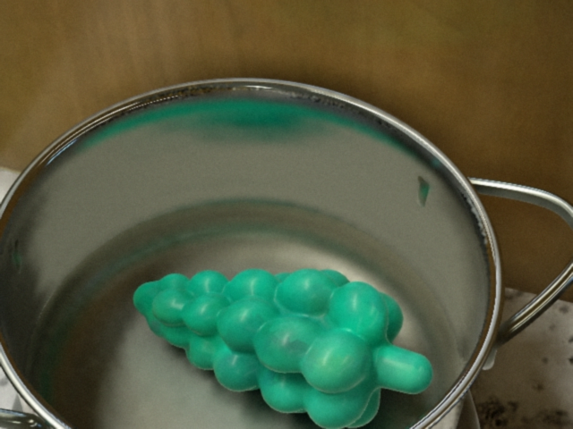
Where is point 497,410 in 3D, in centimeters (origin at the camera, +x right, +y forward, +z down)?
(6.1, 44.0, 5.7)

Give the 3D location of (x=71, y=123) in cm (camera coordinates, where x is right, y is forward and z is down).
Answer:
(-6.7, 47.1, -2.8)

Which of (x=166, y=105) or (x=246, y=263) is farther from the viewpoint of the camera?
(x=246, y=263)

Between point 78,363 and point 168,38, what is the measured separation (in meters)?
0.10

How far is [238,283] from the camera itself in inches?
15.92

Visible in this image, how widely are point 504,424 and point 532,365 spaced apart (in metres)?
0.02

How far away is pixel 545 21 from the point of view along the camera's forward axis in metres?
0.38

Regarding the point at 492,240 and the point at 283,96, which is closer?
the point at 492,240

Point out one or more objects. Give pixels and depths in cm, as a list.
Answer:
- teal toy (315, 340): 38.6 cm

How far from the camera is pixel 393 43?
0.41 metres

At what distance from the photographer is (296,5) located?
40.5 centimetres

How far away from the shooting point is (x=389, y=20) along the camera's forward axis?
39.9 centimetres

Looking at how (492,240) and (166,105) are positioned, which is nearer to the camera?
(492,240)

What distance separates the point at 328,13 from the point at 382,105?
35mm

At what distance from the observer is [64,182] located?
0.41 metres

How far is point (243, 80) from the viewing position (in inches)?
16.32

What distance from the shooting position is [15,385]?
347mm

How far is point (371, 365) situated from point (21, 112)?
5.98 inches
